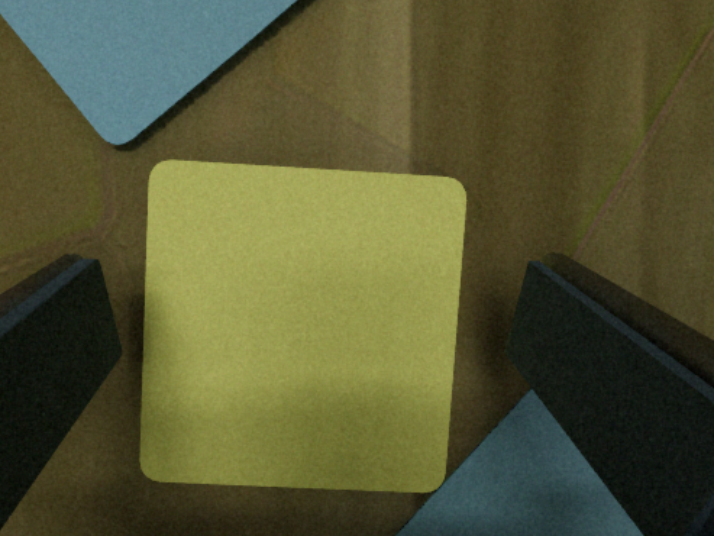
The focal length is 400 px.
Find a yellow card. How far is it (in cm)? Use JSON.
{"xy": [312, 365], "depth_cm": 9.9}
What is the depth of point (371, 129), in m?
0.098
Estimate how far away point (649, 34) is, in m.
0.098
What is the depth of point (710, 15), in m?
0.098
